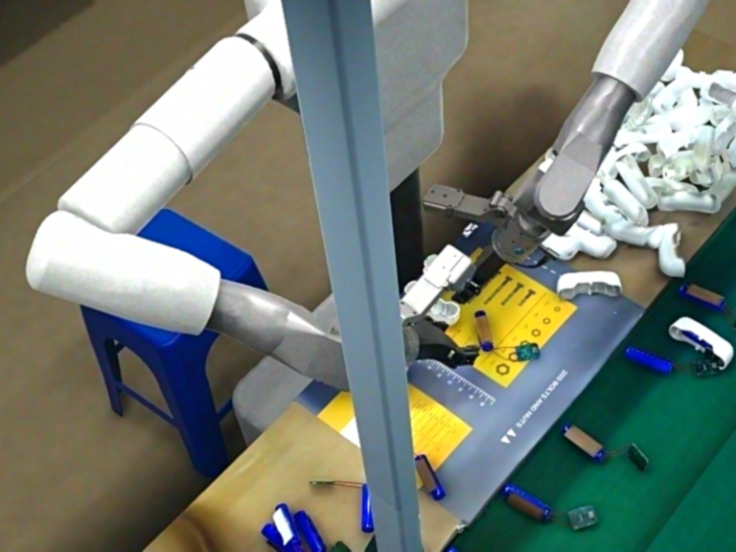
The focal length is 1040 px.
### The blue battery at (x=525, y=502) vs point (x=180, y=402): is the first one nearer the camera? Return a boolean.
true

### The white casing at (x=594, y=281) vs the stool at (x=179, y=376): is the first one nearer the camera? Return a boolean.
true

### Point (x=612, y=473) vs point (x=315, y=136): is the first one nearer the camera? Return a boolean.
false

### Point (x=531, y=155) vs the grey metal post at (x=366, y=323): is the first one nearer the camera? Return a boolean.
false

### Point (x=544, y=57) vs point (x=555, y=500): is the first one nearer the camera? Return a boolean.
false

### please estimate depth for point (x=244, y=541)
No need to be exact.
roughly 1.4 m

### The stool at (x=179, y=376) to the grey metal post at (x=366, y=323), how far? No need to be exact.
roughly 1.3 m

